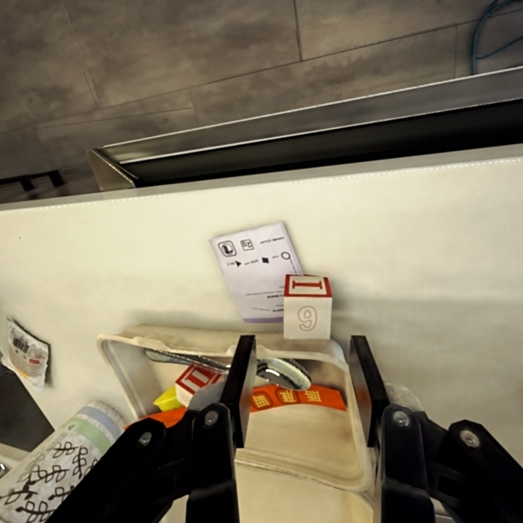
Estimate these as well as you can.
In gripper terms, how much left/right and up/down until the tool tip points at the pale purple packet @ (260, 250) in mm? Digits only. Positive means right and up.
-27, 29
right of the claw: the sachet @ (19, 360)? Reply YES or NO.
NO.
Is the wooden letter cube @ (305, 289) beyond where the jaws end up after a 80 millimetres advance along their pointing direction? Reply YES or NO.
NO.
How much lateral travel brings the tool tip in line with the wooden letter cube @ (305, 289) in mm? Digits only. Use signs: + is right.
3
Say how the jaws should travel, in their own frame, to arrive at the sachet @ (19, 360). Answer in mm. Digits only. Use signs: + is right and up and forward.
-342, -155, 159
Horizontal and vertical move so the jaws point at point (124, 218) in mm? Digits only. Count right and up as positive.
-138, 43
